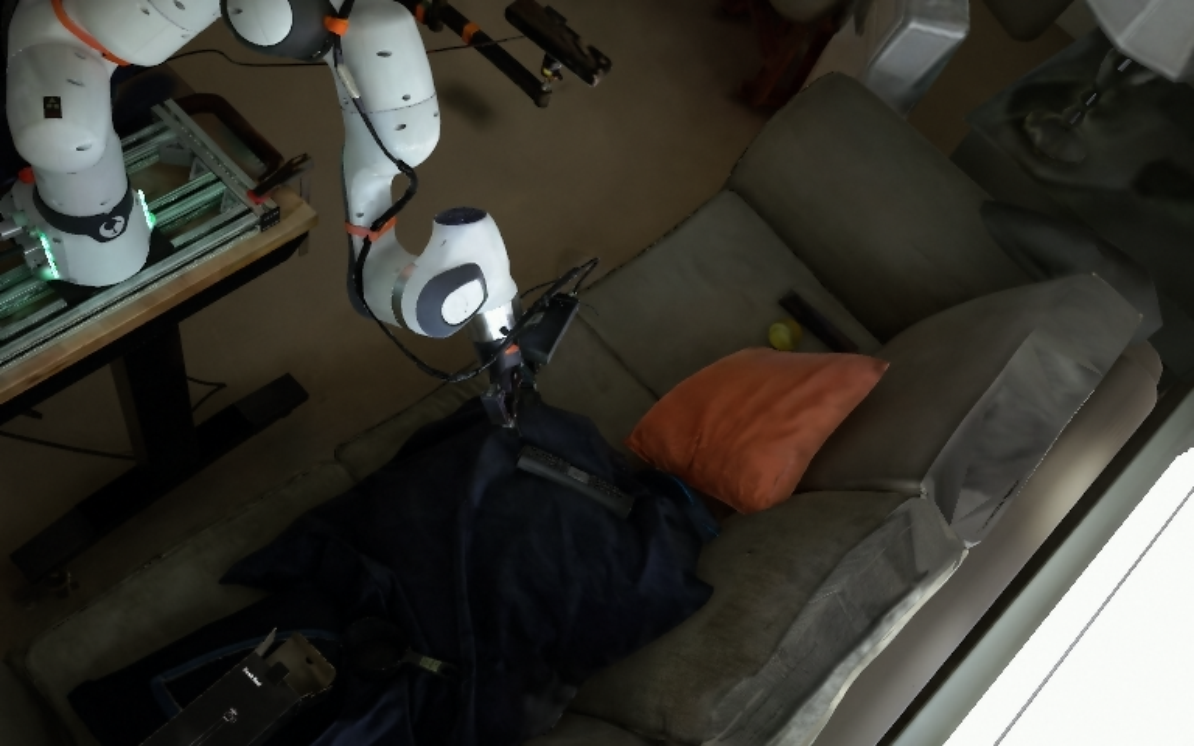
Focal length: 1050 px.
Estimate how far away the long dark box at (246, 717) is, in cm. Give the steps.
Actual span ≈ 10.0 cm
Edge pixels: (216, 682), (267, 741)
Span in pixels = √((267 − 216)² + (741 − 682)²) = 78 px
Depth = focal length × actual span / span in pixels = 1050 × 10.0 / 78 = 134.6 cm
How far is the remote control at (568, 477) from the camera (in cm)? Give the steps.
Actual span ≈ 18.7 cm
Edge pixels: (519, 453), (631, 507)
Span in pixels = √((631 − 519)² + (507 − 453)²) = 124 px
Depth = focal length × actual span / span in pixels = 1050 × 18.7 / 124 = 158.3 cm
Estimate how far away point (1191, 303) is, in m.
2.259
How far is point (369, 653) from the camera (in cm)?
146.6
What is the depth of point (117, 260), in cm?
148.3
